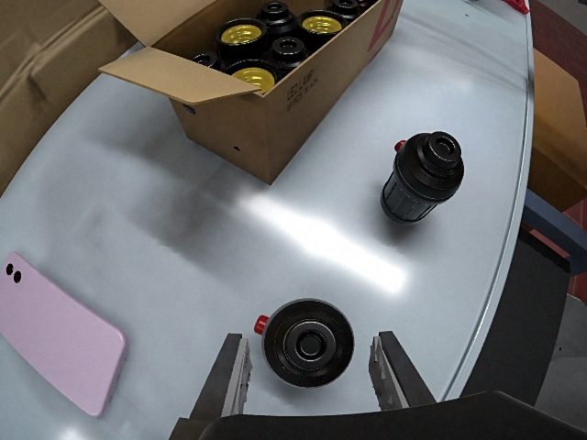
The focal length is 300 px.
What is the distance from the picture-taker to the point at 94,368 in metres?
0.14

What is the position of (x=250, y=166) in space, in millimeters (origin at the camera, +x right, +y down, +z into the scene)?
(-27, -34, 190)

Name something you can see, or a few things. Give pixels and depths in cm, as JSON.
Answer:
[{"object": "small black cylinder", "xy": [307, 359], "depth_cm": 10.0}, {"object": "smartphone", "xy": [65, 361], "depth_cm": 14.5}]

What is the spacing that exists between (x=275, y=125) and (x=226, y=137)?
0.04 meters

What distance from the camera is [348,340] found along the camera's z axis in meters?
0.11

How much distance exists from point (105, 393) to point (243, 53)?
0.741ft

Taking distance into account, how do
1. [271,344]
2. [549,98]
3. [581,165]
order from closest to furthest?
[271,344] < [581,165] < [549,98]

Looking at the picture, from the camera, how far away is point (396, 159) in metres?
0.16

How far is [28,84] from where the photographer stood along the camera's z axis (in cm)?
18.4

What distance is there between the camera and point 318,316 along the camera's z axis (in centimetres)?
11.2

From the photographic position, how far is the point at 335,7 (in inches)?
7.06

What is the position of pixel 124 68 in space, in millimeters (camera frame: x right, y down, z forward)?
(-71, -64, 103)

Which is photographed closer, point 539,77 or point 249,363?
point 249,363

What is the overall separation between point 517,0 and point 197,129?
0.57m

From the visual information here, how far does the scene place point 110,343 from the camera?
0.15 metres

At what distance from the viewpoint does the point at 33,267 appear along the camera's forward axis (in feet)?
0.55

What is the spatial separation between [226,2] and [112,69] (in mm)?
102

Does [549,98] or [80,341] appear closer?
[80,341]
